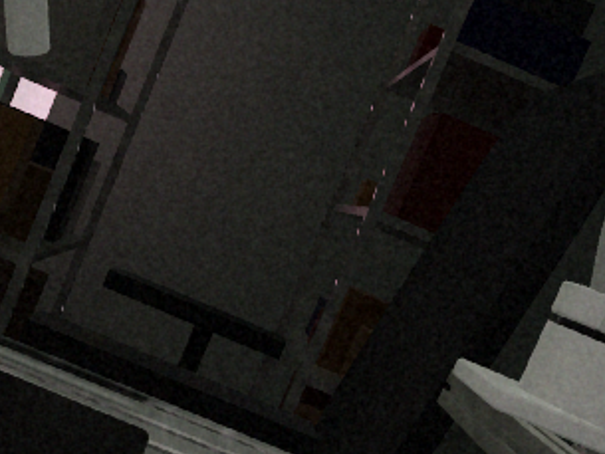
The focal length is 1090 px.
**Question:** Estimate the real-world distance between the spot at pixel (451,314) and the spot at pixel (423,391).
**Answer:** 4.4 inches

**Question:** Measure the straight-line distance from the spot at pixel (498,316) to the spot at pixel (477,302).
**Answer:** 2.2 inches

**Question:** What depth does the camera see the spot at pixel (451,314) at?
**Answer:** 44.0 inches

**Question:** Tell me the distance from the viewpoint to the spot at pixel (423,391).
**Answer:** 40.8 inches

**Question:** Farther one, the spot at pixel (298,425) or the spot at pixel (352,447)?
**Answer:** the spot at pixel (352,447)

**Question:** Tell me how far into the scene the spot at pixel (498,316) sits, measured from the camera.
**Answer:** 39.3 inches

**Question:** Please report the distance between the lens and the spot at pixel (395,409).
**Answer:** 43.0 inches

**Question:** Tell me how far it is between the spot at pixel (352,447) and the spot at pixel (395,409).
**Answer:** 4.0 inches

